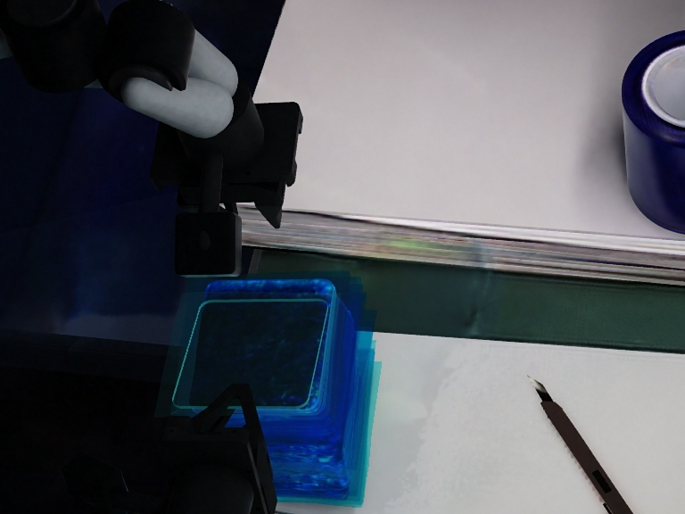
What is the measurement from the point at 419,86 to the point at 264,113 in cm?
41.3

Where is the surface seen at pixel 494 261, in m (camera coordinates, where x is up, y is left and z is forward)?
(-0.004, -0.136, 1.464)

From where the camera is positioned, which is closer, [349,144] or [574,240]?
[574,240]

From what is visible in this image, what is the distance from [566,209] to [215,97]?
1.509 ft

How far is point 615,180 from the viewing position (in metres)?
1.445

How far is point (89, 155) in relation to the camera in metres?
2.152

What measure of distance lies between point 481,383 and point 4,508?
856 millimetres

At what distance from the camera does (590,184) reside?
144.8 cm

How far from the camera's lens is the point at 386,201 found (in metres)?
1.479

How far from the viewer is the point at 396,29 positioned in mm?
1585

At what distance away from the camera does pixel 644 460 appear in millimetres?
1342

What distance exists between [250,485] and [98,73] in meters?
0.307

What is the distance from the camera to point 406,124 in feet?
4.992

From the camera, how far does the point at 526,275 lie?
1.462 meters

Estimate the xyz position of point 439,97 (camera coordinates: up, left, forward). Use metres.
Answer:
(0.149, -0.091, 1.531)

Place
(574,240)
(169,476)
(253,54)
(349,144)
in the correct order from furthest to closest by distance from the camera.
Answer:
(253,54) > (349,144) > (574,240) > (169,476)

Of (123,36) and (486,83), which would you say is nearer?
(123,36)
